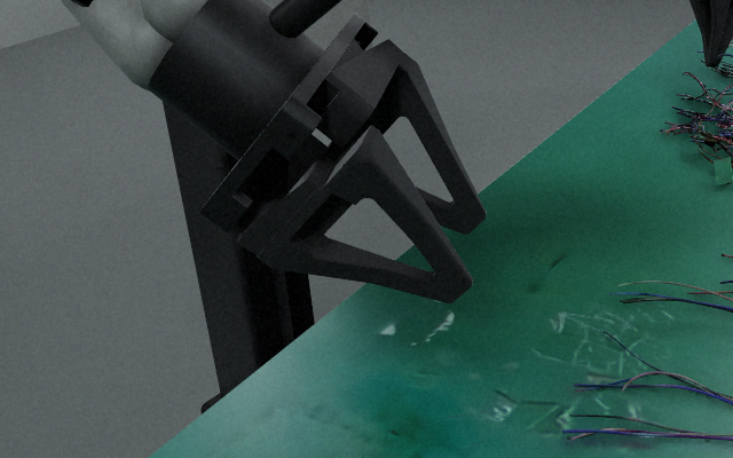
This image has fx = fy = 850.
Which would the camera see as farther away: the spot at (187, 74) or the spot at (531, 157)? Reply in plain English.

The spot at (531, 157) is the more distant one.

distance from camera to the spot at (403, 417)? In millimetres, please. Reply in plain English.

Somewhere near 507 mm.

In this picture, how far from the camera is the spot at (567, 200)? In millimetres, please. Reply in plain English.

It's 750 mm away.

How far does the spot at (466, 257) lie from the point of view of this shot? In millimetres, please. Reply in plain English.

About 675 mm from the camera.

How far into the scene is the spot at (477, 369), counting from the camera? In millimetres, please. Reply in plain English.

I'd estimate 543 mm.

